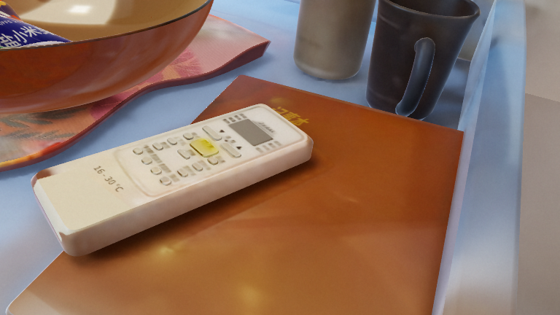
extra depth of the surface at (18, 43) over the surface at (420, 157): 64mm.
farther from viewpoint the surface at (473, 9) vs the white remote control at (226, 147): The surface at (473, 9).
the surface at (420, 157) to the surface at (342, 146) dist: 51mm.
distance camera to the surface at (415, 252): 232mm.
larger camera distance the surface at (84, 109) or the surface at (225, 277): The surface at (84, 109).
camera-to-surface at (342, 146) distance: 305mm.
